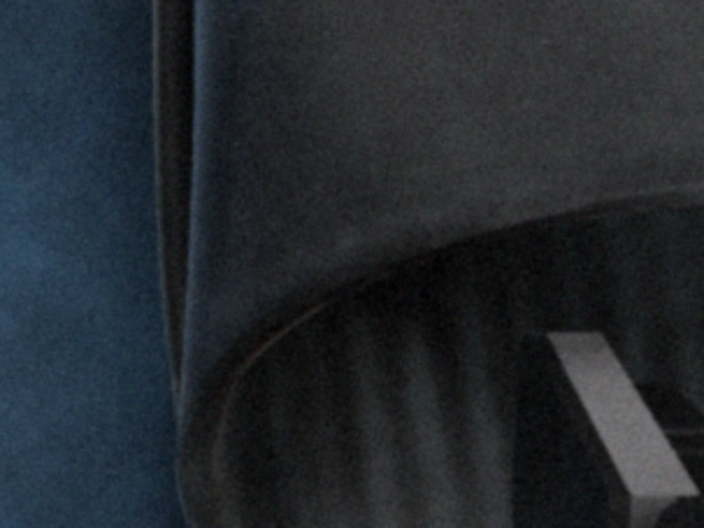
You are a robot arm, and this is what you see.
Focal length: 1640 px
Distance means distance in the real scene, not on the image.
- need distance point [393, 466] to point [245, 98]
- approx. 5.7 centimeters
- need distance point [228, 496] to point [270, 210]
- approx. 3.6 centimeters
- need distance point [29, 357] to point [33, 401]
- approx. 0.5 centimeters
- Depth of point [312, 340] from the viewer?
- approx. 18.7 centimeters
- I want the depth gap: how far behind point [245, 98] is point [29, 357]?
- approx. 5.0 centimeters
